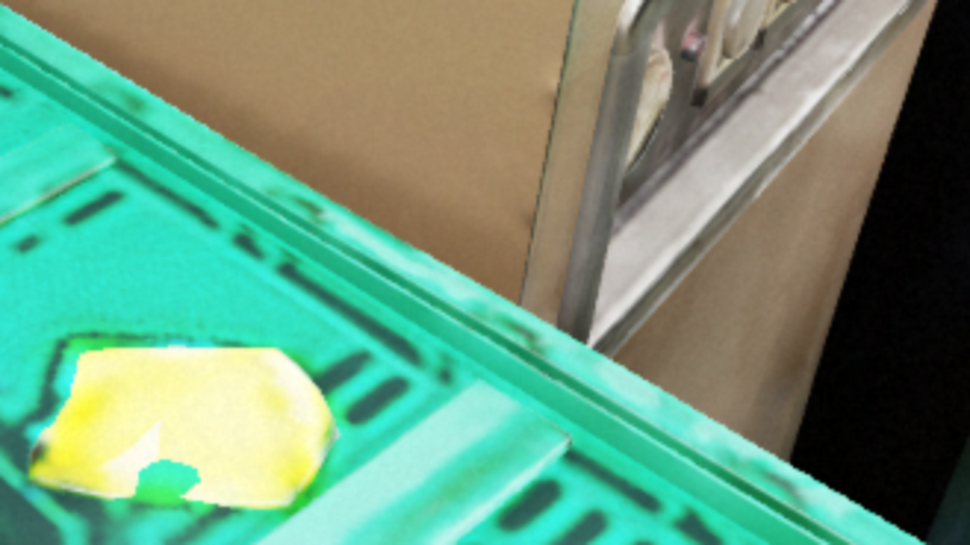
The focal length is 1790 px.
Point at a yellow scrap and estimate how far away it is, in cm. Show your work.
Pixel: (122, 410)
Edges: (59, 414), (338, 433)
Apparent size = sqrt((338 - 59)^2 + (433 - 414)^2) = 280 px
True size ≈ 7.5 cm
Depth = focal length * true size / apparent size = 1790 * 7.5 / 280 = 47.9 cm
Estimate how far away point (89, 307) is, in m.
0.52
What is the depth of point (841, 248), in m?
1.02
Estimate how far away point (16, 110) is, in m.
0.60
